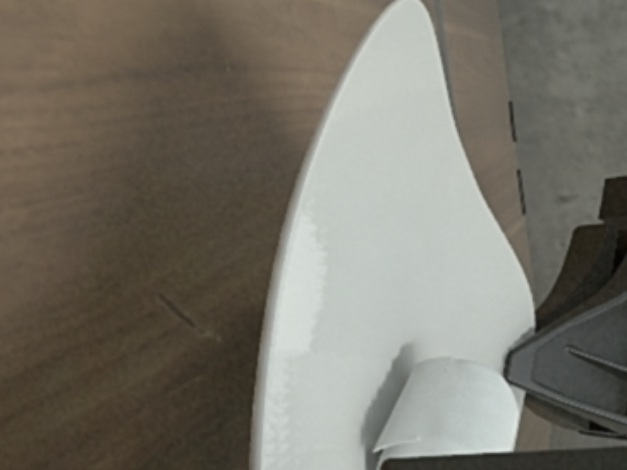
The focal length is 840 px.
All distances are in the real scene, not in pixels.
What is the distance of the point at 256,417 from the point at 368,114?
0.10 m

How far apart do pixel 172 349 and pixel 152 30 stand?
0.330 feet

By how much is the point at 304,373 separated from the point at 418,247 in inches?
4.09

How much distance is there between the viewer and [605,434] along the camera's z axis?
403mm

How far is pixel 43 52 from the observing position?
217 millimetres

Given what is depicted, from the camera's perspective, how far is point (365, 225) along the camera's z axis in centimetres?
23.9

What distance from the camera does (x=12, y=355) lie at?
0.653 feet

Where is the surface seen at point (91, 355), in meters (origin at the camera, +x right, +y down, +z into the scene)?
(-0.059, 0.032, 0.225)

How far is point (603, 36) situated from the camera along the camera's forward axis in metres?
0.77

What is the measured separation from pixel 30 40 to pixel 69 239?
0.05m

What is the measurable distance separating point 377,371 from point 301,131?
14.4 cm

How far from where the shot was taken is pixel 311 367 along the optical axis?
0.654 ft

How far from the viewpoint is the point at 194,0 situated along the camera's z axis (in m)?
0.29

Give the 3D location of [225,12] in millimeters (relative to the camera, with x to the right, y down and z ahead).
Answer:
(-33, -83, 308)

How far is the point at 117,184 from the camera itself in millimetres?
241

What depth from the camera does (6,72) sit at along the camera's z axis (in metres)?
0.20

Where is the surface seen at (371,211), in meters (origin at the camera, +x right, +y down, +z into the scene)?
(0.017, -0.007, 0.243)
